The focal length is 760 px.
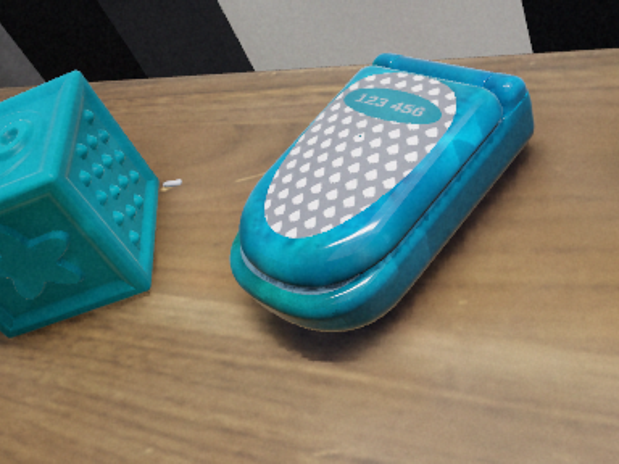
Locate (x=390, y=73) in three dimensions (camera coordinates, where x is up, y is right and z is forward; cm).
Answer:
(4.5, 2.3, 21.7)

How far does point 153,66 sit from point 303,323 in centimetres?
58.5

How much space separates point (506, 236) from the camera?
20.4 cm

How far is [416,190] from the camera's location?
0.614ft

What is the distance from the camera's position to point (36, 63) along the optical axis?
30.35 inches

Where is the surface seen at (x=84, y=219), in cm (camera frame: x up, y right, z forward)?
(0.3, -6.5, 21.8)

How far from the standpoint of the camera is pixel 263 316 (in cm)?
21.8

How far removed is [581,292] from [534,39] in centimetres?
38.6

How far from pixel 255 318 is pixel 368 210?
0.054 meters

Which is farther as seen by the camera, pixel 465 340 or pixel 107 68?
pixel 107 68

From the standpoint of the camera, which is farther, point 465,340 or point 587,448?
point 465,340

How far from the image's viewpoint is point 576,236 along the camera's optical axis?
7.70 inches

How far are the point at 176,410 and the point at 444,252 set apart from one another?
0.085 meters

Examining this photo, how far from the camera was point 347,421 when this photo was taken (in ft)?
0.607

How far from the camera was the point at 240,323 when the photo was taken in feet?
0.720

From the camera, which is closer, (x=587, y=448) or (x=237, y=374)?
(x=587, y=448)

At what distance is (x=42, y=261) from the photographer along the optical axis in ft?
0.753
